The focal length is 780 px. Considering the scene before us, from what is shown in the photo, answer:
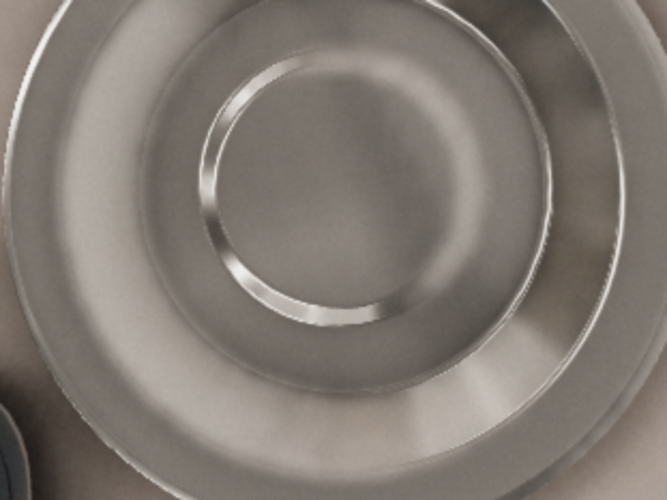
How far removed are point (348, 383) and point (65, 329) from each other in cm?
5.9

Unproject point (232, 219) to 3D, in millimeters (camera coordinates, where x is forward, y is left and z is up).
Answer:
(168, 22, 7)

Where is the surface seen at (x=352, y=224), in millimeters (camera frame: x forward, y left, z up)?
(167, -4, 6)

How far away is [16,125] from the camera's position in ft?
0.510

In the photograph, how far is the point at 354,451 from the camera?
16.1 centimetres

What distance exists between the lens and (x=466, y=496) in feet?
0.510

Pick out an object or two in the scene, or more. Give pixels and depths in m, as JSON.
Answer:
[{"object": "silver metal dish", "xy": [442, 136], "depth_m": 0.165}]

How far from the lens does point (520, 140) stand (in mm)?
166

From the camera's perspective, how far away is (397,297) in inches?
6.59

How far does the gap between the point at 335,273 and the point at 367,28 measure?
53 millimetres

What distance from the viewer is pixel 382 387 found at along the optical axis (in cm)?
17.0

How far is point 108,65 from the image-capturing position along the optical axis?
15.8 cm

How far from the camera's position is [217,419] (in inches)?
6.37
